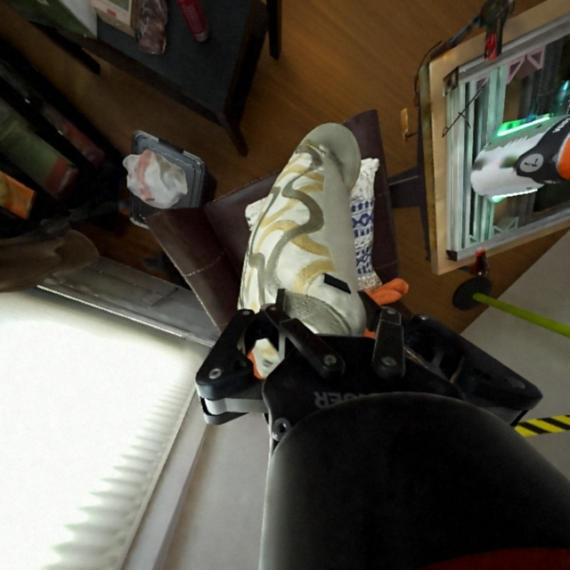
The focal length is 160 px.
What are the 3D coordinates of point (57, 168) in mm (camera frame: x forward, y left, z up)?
(746, 1031, 527)

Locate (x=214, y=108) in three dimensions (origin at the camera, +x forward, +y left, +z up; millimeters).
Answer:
(637, 274, 685)

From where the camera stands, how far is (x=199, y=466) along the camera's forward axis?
578mm

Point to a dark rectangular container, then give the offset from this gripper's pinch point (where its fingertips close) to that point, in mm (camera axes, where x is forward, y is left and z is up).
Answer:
[208, 195], offset (851, 508, 567)

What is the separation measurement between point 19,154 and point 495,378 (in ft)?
5.053

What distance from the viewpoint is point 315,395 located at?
6.4 centimetres

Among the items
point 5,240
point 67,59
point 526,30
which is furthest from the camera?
point 67,59

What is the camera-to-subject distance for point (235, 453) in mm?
649

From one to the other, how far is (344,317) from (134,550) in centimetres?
76.5

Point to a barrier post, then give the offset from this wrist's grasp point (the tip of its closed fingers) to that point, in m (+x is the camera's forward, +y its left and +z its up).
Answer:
(564,329), offset (0.847, -1.695, -0.263)

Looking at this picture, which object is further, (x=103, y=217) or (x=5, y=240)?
(x=103, y=217)

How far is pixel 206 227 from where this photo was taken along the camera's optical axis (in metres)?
0.756

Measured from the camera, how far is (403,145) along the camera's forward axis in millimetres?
1085

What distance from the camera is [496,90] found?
41.1cm

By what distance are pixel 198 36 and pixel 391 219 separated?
0.901 meters

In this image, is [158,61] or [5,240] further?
[5,240]

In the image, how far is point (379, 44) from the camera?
0.908 metres

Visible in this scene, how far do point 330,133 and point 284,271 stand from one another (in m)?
0.367

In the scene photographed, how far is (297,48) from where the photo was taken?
900 millimetres

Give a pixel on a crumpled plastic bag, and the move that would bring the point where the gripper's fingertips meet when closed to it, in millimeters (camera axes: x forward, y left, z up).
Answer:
[149,169], offset (589, 663, 544)
